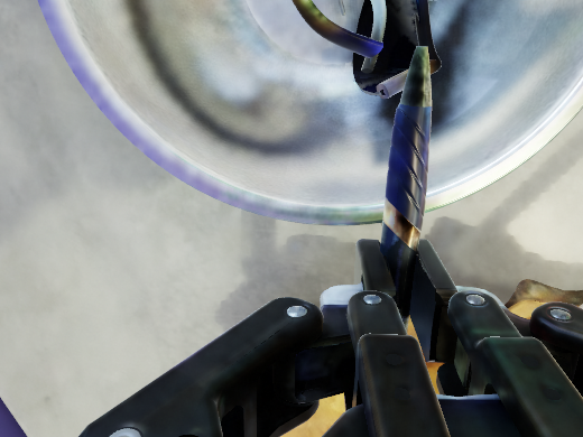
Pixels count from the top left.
how far away is the pen seen at x=401, y=183 from the camera in this shot
Reply in plain English.
=> It's roughly 142 millimeters from the lens.
Has the spot at x=413, y=303 got more than 310 millimeters of space between it and the camera? Return a boolean.
=> False
From where this photo was taken, how far away is the spot at x=416, y=402? Reply in plain English.
=> Depth: 83 millimeters.
the depth at the spot at x=219, y=266? Reply in plain English.
=> About 267 millimeters.
